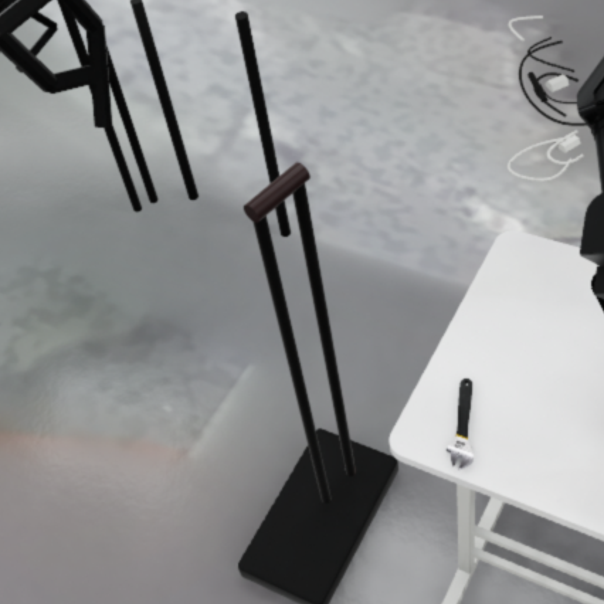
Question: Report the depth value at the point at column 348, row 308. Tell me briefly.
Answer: 303 centimetres or so.

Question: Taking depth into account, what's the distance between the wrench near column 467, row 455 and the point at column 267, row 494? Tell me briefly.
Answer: Looks like 98 centimetres.

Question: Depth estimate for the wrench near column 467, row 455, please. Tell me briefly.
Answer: 180 centimetres.

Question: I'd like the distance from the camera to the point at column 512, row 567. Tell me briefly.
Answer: I'd estimate 227 centimetres.

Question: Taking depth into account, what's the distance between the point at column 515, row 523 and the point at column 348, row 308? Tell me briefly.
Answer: The distance is about 83 centimetres.

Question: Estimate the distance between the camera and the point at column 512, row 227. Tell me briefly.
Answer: 315 centimetres from the camera.

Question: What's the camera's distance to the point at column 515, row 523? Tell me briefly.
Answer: 253 centimetres, roughly.

